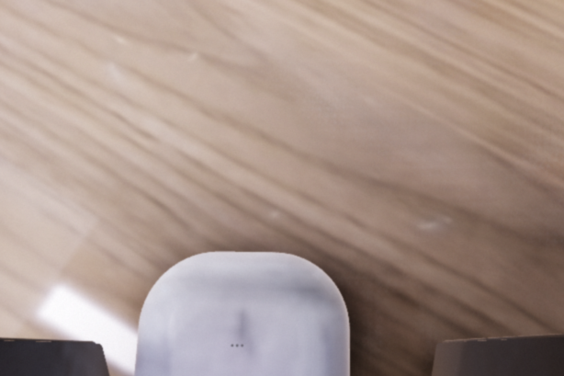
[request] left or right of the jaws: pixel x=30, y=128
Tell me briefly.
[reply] Hmm, left.
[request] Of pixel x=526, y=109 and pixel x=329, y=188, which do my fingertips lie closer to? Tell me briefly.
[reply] Nearer: pixel x=329, y=188
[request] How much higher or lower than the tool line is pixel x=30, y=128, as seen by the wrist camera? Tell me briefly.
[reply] Looks like 3.8 cm up.
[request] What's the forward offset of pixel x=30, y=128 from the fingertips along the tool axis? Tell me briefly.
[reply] About 5.1 cm, forward only.
